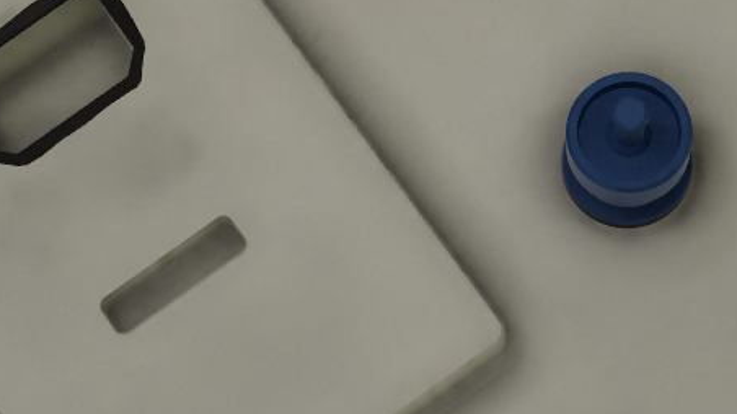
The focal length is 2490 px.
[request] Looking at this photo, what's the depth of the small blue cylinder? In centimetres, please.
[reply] 26.1
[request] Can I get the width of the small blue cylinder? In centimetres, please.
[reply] 1.4
